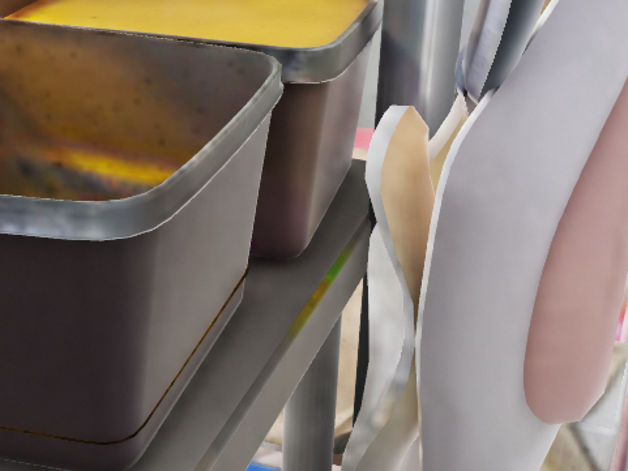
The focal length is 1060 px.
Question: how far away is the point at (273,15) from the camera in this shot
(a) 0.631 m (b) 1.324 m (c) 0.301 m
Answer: a

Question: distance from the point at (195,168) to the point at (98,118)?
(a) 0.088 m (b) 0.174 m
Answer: b

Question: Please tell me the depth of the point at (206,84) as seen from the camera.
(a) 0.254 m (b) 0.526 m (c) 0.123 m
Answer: b

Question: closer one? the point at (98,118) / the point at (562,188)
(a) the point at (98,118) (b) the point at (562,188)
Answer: b

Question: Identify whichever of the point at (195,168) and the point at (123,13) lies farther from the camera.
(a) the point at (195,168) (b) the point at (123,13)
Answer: b

